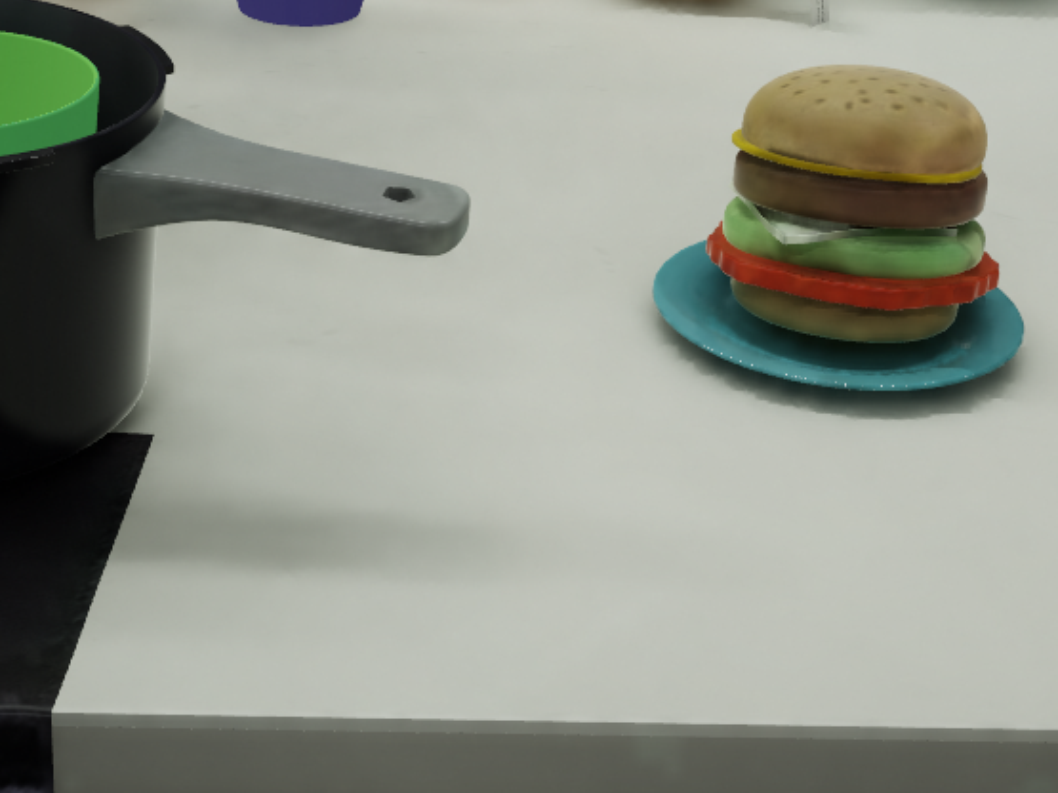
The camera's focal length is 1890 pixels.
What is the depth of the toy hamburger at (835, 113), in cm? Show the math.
True span ≈ 6.5 cm
Edge pixels: (747, 104), (987, 130)
Apparent span = √((987 − 747)² + (130 − 104)²) = 241 px
Depth = focal length × true span / apparent span = 1890 × 6.5 / 241 = 51.0 cm
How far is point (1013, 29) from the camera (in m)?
0.843
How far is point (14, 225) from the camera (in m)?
0.385
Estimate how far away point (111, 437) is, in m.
0.442
